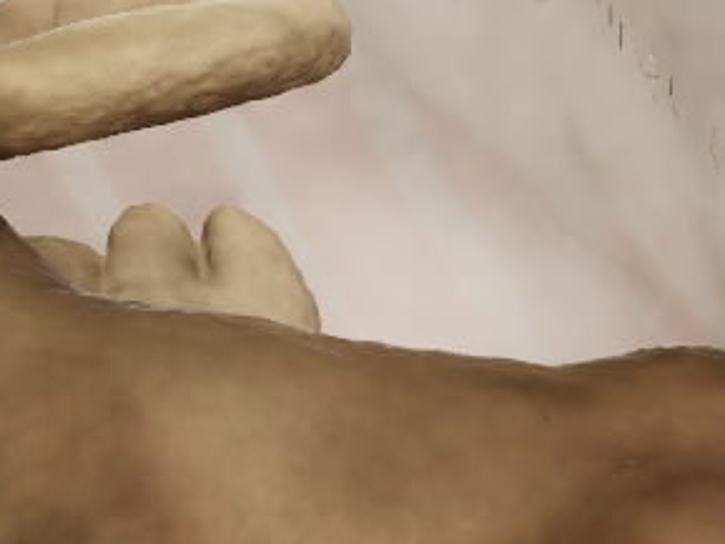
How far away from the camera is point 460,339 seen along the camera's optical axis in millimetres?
317

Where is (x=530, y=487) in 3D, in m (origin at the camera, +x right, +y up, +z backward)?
(0.016, -0.021, -0.227)

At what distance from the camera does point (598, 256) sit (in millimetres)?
322

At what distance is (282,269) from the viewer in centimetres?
30.0

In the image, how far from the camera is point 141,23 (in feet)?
0.783

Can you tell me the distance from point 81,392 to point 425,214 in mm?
114

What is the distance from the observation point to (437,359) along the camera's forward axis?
241 millimetres

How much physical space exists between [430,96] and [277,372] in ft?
0.385

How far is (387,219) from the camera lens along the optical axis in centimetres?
33.2

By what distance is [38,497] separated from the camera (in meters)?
0.221

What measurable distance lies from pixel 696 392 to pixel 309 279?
9.4 cm

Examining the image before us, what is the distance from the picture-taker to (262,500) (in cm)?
22.1

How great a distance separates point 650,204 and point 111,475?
0.106 m

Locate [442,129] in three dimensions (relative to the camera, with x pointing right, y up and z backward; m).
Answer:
(0.012, 0.021, -0.342)

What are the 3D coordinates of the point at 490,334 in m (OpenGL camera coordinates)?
(0.017, -0.009, -0.318)

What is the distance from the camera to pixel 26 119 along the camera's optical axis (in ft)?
0.785
